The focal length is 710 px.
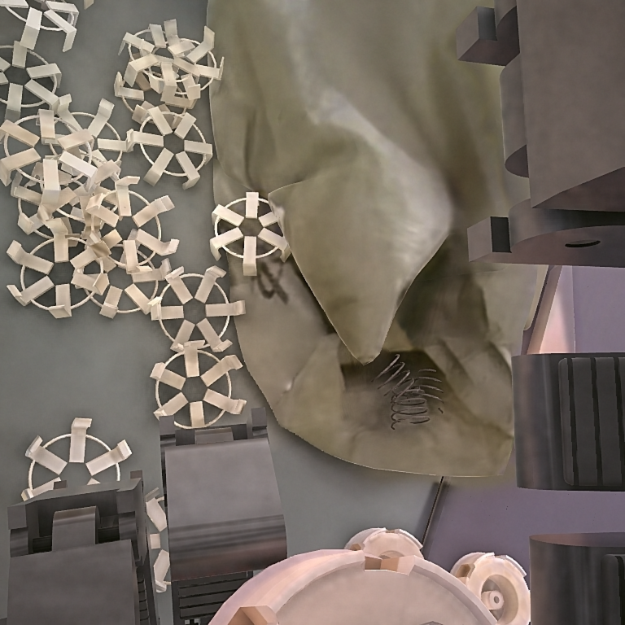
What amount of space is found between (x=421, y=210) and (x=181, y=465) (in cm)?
35.4

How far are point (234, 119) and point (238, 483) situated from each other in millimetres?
433

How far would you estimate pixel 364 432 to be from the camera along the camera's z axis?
0.493m

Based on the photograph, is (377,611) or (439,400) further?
(439,400)

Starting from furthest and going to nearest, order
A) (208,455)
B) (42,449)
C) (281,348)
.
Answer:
(281,348), (42,449), (208,455)

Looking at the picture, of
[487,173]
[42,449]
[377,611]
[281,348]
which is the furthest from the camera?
[487,173]

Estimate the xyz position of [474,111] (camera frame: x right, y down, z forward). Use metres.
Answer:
(0.120, -0.148, 0.524)

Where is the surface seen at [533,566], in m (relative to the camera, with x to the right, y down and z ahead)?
(0.032, 0.037, 0.104)

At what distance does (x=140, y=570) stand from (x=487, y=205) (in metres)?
0.384

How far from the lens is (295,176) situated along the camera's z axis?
1.664 ft

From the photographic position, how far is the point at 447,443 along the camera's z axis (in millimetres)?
494

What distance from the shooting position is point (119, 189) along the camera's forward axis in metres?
0.457

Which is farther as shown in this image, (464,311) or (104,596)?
(464,311)

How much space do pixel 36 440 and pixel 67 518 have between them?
26.9 cm

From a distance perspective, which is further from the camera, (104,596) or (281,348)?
(281,348)

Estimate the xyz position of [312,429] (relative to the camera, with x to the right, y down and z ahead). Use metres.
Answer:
(0.000, 0.078, 0.471)

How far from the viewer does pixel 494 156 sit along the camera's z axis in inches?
20.61

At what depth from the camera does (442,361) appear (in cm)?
50.8

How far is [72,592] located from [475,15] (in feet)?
0.396

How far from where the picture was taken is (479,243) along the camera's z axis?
68mm

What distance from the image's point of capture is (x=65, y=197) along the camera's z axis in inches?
17.43

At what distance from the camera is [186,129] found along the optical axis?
52.1cm

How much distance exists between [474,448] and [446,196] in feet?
0.571
